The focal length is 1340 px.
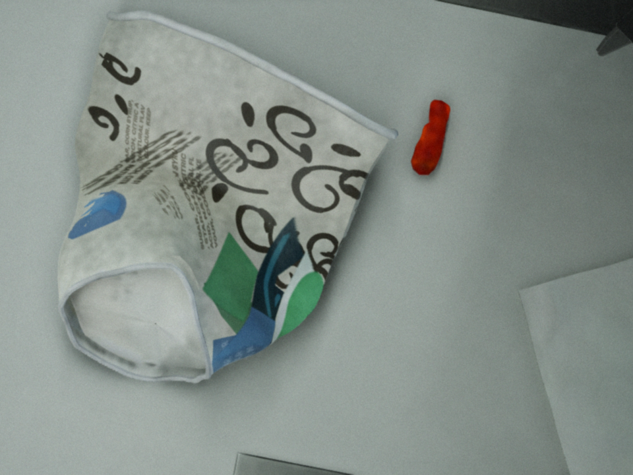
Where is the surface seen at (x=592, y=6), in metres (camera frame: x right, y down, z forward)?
(0.105, -0.088, 0.515)

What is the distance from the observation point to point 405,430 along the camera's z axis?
1.538ft

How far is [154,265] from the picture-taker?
0.41 m

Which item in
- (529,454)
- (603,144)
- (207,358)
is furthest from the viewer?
(603,144)

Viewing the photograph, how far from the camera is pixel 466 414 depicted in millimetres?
473

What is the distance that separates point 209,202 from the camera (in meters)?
0.44

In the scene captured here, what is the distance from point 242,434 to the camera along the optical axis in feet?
1.51

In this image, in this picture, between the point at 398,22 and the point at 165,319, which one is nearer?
the point at 165,319

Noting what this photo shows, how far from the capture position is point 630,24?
313 millimetres

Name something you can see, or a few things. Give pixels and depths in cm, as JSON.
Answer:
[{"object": "crumpled paper cup", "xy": [274, 180], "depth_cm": 44.7}]

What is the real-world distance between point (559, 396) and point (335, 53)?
149 millimetres

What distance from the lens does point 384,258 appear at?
0.48m

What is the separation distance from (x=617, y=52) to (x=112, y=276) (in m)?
0.22

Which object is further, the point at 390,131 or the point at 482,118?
the point at 482,118

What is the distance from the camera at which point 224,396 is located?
0.46 m

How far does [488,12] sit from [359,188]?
0.11m

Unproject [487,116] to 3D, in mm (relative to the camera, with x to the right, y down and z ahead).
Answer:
(64, -45, 500)

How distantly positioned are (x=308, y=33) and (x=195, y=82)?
0.07 meters
